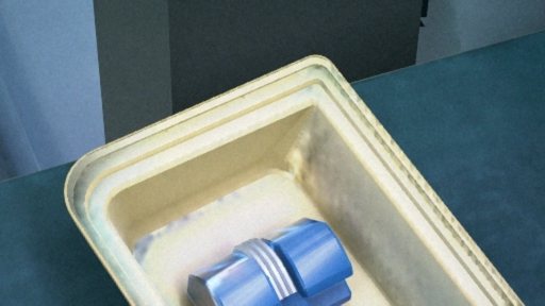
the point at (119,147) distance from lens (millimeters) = 778
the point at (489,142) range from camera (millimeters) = 846
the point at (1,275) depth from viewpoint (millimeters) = 800
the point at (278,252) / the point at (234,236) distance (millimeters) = 40
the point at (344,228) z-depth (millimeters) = 807
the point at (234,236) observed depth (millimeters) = 813
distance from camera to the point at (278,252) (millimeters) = 777
